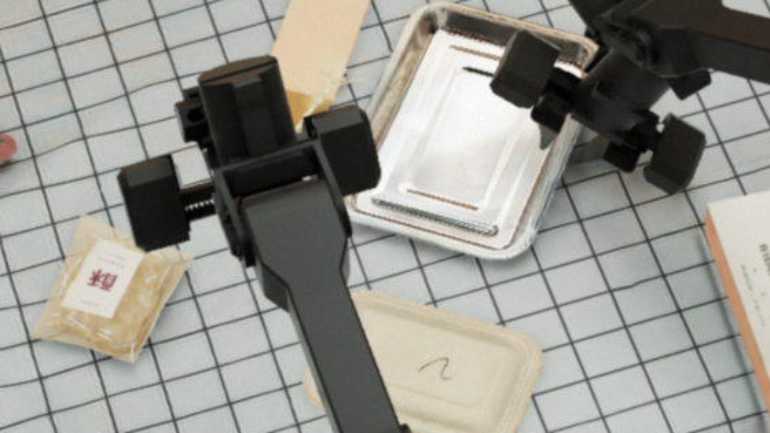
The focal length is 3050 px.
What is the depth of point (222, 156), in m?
2.096
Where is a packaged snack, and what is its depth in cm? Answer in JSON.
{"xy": [94, 292], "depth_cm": 253.3}
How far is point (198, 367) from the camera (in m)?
2.526
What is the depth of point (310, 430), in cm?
248.4
